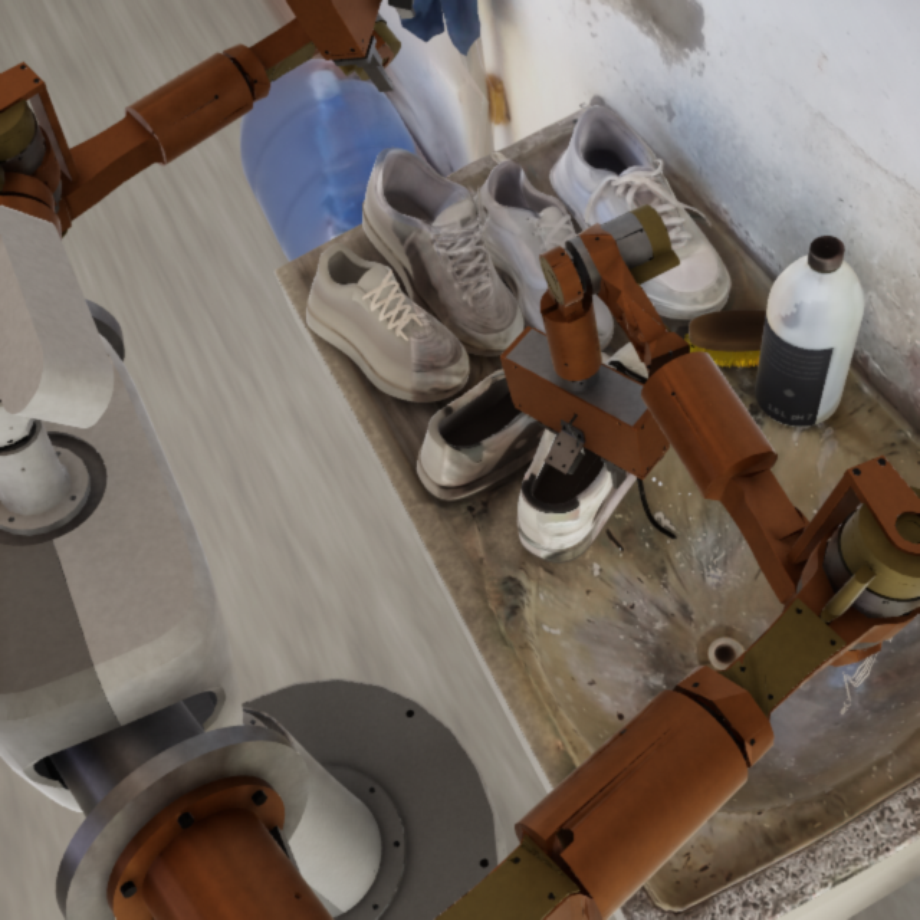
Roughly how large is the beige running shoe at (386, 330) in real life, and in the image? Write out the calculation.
Actual size ~ 21.8 cm
Endpoints: (317, 269), (456, 392)
Apparent size = sqrt((456 - 317)**2 + (392 - 269)**2) = 186 px
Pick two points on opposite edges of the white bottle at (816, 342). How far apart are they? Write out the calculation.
Actual size ~ 9.0 cm
Endpoints: (763, 334), (853, 349)
Apparent size = sqrt((853 - 763)**2 + (349 - 334)**2) = 91 px
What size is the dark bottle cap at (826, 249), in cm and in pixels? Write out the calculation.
Actual size ~ 3.5 cm
Endpoints: (826, 235), (826, 271)
Apparent size = 271 - 235 = 36 px
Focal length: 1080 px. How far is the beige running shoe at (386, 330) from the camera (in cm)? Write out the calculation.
Depth = focal length * actual size / apparent size = 1080 * 21.8 / 186 = 126.6 cm
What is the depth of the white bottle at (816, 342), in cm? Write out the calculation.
Depth = focal length * actual size / apparent size = 1080 * 9.0 / 91 = 106.8 cm
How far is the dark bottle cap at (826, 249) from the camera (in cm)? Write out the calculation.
Depth = focal length * actual size / apparent size = 1080 * 3.5 / 36 = 105.0 cm
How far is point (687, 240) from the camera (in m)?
1.278
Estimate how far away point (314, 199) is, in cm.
223.4
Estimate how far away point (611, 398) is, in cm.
95.1
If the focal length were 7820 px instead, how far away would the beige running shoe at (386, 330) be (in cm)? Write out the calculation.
Depth = focal length * actual size / apparent size = 7820 * 21.8 / 186 = 916.5 cm
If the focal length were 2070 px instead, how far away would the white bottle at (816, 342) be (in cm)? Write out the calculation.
Depth = focal length * actual size / apparent size = 2070 * 9.0 / 91 = 204.7 cm
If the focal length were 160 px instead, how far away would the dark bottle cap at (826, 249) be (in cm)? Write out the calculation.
Depth = focal length * actual size / apparent size = 160 * 3.5 / 36 = 15.6 cm
